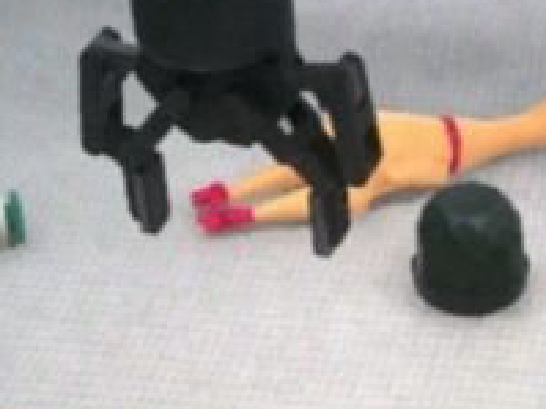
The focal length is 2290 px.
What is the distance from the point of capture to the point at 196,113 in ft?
3.583

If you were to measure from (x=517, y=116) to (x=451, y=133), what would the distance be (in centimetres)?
6.7

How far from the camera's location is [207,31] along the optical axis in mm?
1034

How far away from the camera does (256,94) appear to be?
1073 mm

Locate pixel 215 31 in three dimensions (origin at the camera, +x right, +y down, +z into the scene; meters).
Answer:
(-0.026, -0.078, 1.034)

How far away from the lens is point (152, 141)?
1103mm

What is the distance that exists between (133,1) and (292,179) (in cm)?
66.3

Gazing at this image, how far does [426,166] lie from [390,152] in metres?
0.033

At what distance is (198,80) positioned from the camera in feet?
3.546

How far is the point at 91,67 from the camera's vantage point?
1097mm

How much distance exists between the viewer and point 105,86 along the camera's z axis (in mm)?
1102

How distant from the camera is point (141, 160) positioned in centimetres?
111.8

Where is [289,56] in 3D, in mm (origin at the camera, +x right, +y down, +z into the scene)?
(8, -69, 1064)
